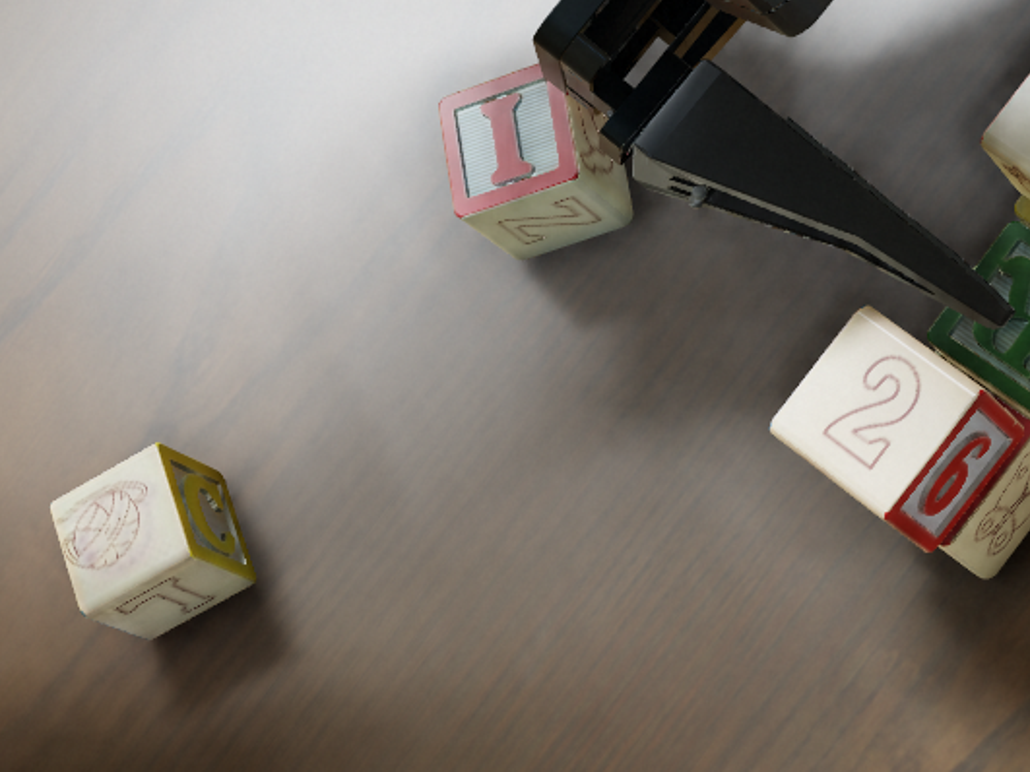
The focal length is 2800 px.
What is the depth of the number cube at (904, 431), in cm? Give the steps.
Actual span ≈ 4.1 cm
Opposite edges: (816, 363), (981, 491)
Span in pixels = √((981 - 816)² + (491 - 363)²) = 209 px
Depth = focal length × actual span / span in pixels = 2800 × 4.1 / 209 = 54.9 cm
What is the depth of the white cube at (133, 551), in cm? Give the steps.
Actual span ≈ 4.2 cm
Opposite edges: (73, 585), (230, 499)
Span in pixels = √((230 - 73)² + (585 - 499)²) = 179 px
Depth = focal length × actual span / span in pixels = 2800 × 4.2 / 179 = 65.7 cm
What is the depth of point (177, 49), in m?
0.686
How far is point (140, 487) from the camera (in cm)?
61.6
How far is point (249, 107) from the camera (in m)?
0.671
